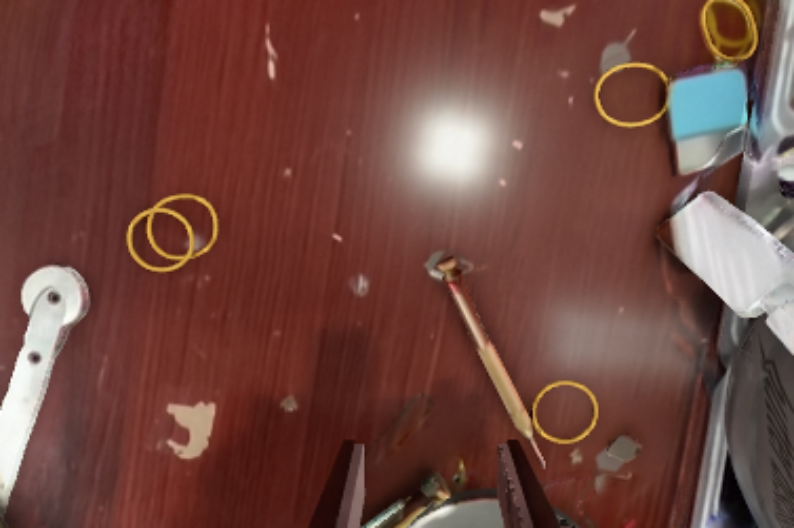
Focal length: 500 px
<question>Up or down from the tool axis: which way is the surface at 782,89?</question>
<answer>Move the gripper up.</answer>
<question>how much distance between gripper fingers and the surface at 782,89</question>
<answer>My estimate: 23.9 centimetres.</answer>
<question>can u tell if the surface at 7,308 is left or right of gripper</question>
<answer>Confirmed: left.</answer>
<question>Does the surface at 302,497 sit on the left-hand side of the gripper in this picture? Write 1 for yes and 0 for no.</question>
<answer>1</answer>
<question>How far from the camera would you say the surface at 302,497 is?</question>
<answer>I'd say 25.5 centimetres.</answer>
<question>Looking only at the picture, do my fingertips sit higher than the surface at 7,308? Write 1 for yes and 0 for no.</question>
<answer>0.</answer>
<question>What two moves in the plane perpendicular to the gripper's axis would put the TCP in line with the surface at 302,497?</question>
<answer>Move the gripper 6.4 centimetres to the left and 6.8 centimetres down.</answer>
